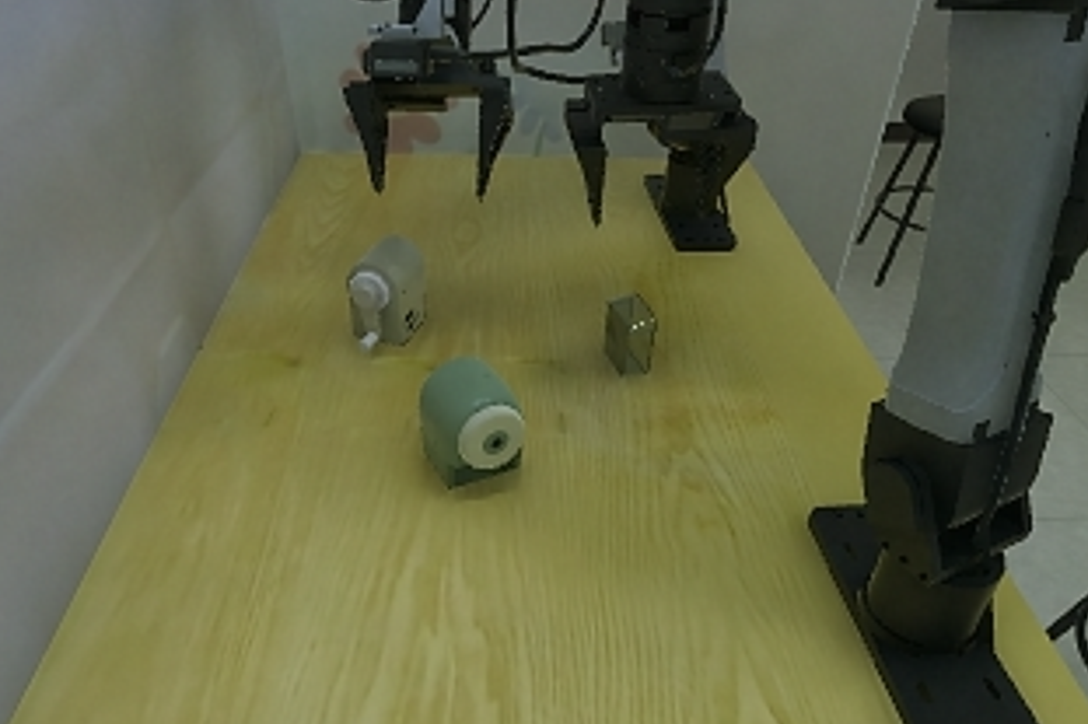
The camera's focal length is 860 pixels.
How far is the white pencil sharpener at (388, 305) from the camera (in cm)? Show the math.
Actual size ≈ 9.4 cm
Endpoints: (381, 237), (393, 345)
Size in the image = sqrt((393 - 381)^2 + (345 - 237)^2) = 109 px
Depth = focal length * actual size / size in the image = 860 * 9.4 / 109 = 74.2 cm
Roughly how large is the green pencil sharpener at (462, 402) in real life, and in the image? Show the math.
Actual size ≈ 9.4 cm
Endpoints: (449, 360), (488, 478)
Size in the image = sqrt((488 - 449)^2 + (478 - 360)^2) = 124 px
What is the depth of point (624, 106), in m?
0.58
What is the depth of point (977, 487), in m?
0.44
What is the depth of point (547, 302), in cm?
84.2
